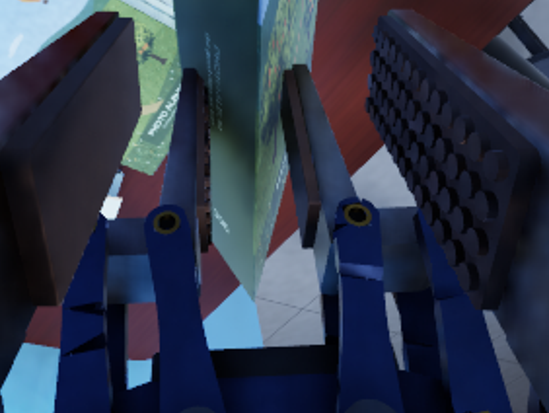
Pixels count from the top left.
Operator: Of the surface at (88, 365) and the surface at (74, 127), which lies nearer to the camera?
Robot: the surface at (74, 127)
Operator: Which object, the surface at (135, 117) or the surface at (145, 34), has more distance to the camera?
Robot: the surface at (145, 34)
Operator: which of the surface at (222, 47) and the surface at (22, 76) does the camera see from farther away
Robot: the surface at (222, 47)
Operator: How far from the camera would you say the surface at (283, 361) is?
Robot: 0.102 metres
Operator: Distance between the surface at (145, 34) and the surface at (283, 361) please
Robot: 0.320 metres
